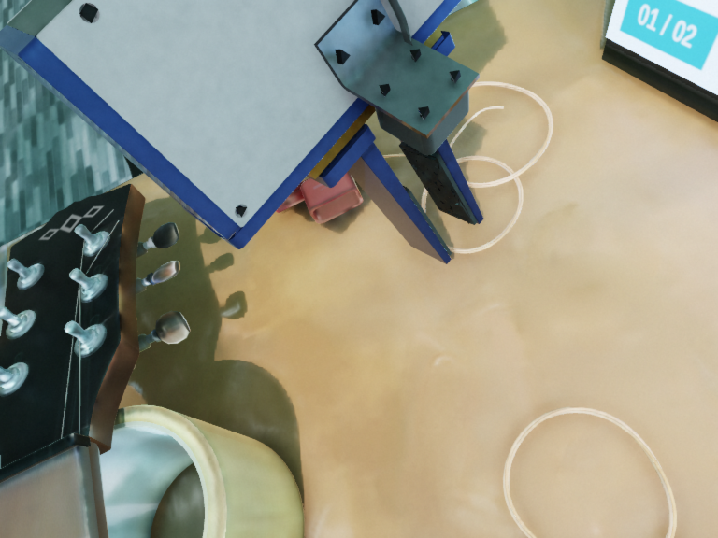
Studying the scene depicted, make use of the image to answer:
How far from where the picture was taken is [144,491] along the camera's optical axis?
10.94 inches

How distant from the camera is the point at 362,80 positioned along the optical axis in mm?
185

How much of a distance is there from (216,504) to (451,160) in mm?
168

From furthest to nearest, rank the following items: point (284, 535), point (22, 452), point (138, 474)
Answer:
point (138, 474) > point (284, 535) > point (22, 452)

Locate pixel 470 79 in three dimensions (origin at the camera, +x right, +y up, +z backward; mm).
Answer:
(35, 60, -177)

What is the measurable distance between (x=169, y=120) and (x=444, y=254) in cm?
15.0

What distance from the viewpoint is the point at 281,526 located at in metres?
0.240

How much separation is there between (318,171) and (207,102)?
50mm

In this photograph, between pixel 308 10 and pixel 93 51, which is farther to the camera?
pixel 308 10

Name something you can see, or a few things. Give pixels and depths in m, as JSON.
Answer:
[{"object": "string coil", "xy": [554, 413], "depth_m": 0.249}, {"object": "coiled guitar strings", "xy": [512, 176], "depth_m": 0.303}, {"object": "acoustic guitar", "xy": [56, 397], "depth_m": 0.228}]

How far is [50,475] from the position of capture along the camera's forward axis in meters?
0.199

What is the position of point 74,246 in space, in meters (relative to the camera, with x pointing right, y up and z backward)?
(-0.147, 0.012, -0.290)

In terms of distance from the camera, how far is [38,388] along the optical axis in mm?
235

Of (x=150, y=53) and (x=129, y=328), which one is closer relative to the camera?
(x=150, y=53)

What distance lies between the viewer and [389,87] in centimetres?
18.1

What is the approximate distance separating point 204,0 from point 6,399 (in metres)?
0.189

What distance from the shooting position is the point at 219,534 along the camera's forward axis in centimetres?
19.8

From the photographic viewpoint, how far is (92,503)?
19.4cm
